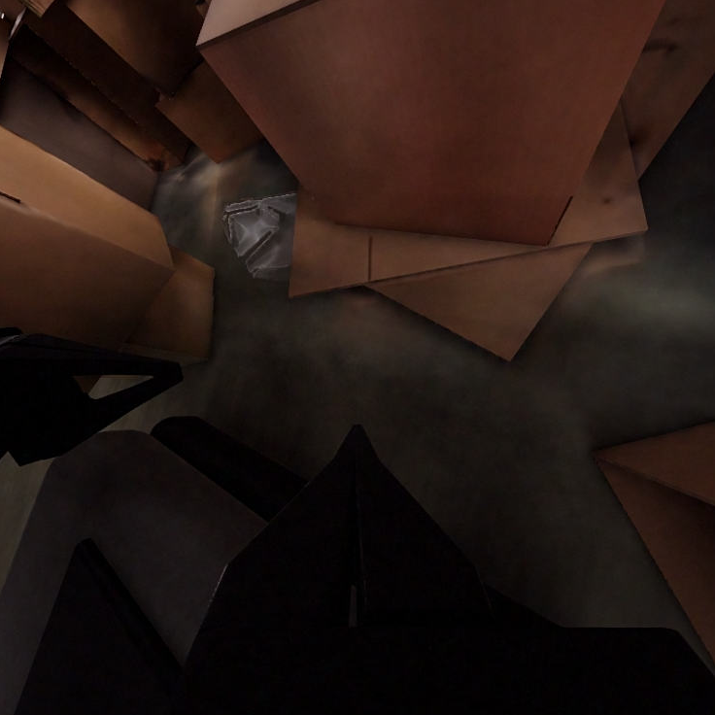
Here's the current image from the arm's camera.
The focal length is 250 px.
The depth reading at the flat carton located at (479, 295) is 251 millimetres.
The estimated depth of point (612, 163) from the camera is 217 millimetres.
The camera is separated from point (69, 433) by 156 millimetres.
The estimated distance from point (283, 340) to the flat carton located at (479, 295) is 284 millimetres.
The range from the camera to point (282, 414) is 368 millimetres.
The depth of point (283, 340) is 394 millimetres.
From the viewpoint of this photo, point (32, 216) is 224 millimetres away.
